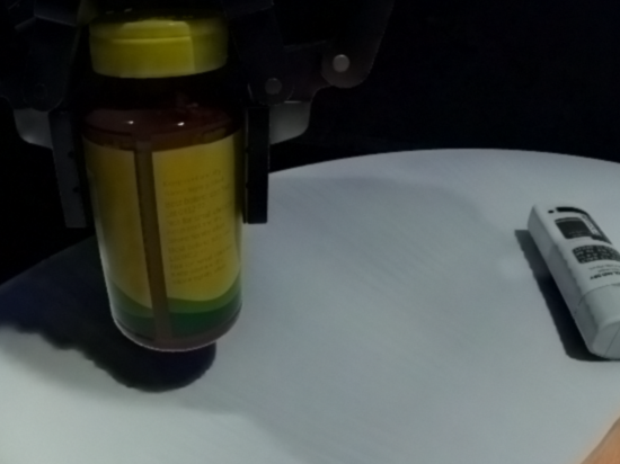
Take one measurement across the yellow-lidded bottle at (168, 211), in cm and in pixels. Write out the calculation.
Physical size ≈ 4.5 cm
Edge pixels: (93, 216), (241, 208)
Apparent size = √((241 - 93)² + (216 - 208)²) = 148 px
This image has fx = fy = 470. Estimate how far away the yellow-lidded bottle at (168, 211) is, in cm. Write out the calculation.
Depth = focal length × physical size / apparent size = 470 × 4.5 / 148 = 14.3 cm
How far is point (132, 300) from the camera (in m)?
0.140
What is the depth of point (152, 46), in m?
0.110
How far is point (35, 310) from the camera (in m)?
0.206
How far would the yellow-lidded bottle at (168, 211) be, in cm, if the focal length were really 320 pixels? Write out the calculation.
Depth = focal length × physical size / apparent size = 320 × 4.5 / 148 = 9.7 cm
